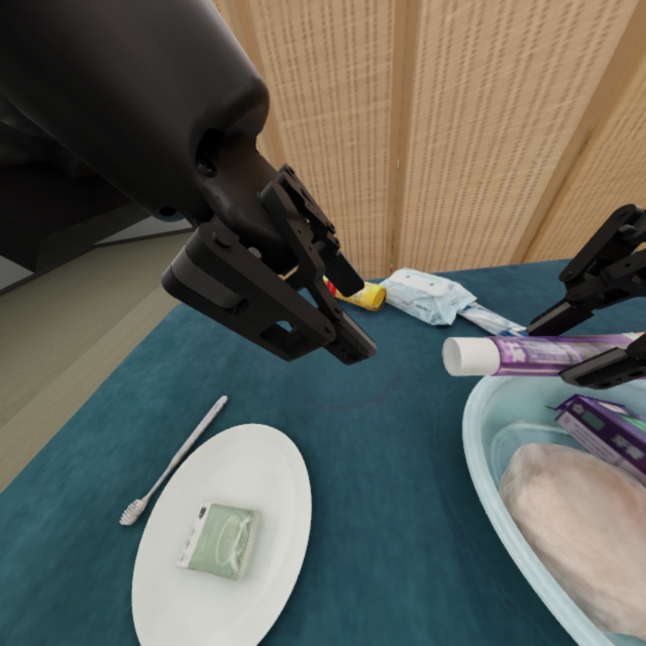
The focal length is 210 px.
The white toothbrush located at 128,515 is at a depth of 0.269 meters.
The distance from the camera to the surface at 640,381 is 0.221 meters.
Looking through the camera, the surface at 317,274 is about 0.094 meters away.
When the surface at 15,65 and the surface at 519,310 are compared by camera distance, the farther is the surface at 519,310.
